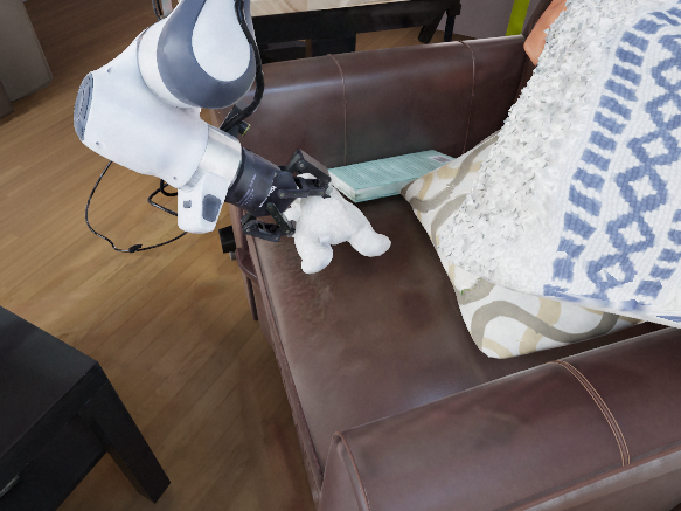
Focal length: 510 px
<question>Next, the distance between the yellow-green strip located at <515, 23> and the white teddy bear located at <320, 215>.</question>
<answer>1.986 m or so.</answer>
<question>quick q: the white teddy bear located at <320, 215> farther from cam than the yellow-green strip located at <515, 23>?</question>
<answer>nope</answer>
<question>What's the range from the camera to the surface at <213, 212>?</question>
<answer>Approximately 0.608 m.</answer>
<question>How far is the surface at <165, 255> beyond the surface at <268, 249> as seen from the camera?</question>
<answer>The surface at <165, 255> sits 0.644 m further back.</answer>
